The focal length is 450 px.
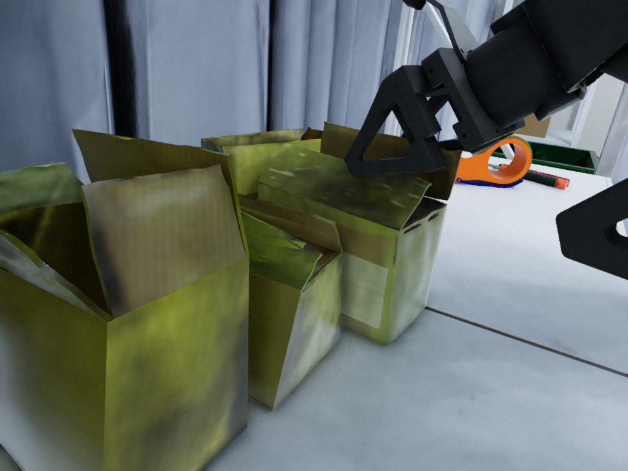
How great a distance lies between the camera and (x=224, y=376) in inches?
9.40

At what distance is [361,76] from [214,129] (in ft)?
1.866

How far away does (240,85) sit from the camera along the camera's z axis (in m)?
0.579

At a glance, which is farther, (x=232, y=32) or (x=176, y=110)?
(x=232, y=32)

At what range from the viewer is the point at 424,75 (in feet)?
0.929

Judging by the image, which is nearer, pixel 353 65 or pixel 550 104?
pixel 550 104

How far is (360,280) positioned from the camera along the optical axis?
0.356 m

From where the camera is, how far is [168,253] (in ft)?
0.615

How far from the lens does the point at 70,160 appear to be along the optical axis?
0.432m

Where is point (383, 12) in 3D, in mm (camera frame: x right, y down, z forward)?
(154, -493, 984)

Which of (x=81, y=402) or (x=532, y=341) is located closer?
(x=81, y=402)

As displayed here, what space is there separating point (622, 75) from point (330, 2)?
615 mm

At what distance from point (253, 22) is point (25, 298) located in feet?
1.613

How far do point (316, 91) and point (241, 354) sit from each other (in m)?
0.641

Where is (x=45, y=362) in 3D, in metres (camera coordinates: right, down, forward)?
(-0.117, 0.055, 0.194)

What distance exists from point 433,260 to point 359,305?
8.5 cm

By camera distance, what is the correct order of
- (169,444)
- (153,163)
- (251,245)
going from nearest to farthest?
(169,444), (153,163), (251,245)

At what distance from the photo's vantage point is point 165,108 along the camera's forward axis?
0.495m

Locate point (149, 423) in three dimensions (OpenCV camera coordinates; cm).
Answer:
(-7.4, 8.5, 20.0)

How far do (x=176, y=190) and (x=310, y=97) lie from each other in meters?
0.644

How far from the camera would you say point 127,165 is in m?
0.272

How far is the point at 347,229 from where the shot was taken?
34.7 cm

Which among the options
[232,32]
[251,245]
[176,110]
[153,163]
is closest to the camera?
[153,163]
